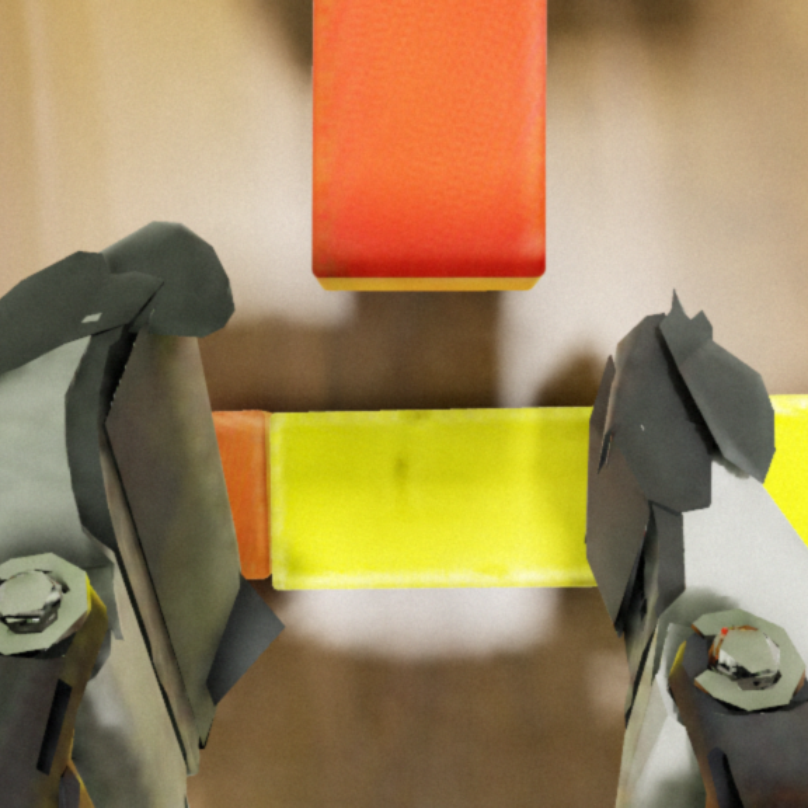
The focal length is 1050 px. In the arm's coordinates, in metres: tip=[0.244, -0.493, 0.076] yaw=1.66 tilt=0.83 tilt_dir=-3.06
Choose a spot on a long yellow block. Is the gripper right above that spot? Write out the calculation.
Long yellow block: at (530, 470)
Going straight down, the gripper lands at: (416, 385)
Error right in the picture: about 0.019 m
Error up in the picture: about -0.015 m
Picture right, in the arm's axes = (cos(yaw), sin(yaw)) = (cos(1.66), sin(1.66)) = (-0.089, 0.996)
Picture up, in the arm's axes = (-sin(yaw), cos(yaw)) = (-0.996, -0.089)
Move = error right * picture right + error up * picture up = 0.019 * (-0.089, 0.996) + (-0.015) * (-0.996, -0.089) = (0.013, 0.020) m
New position = tip + move = (0.244, -0.493) + (0.013, 0.020) = (0.257, -0.473) m
Distance to move = sqrt(0.013^2 + 0.020^2) = 0.024 m
Lined up (within 0.02 m)? 0.024 >= 0.02, so no
